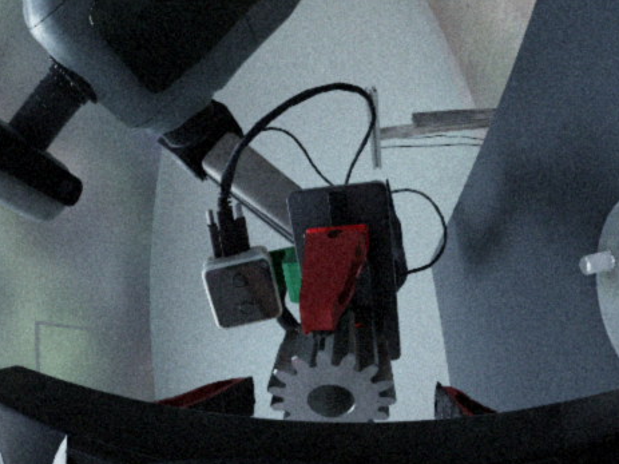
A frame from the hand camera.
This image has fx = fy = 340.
(1) What's the depth to the spot at (166, 46)? Roughly is fine.
Solution: Approximately 32 cm
(2) Estimate the distance that separates the spot at (591, 146) and the spot at (551, 221). Roughly is fine.
Solution: Approximately 11 cm
(3) Depth of the spot at (532, 244) from the viewer? Roughly is fine.
Solution: Approximately 33 cm
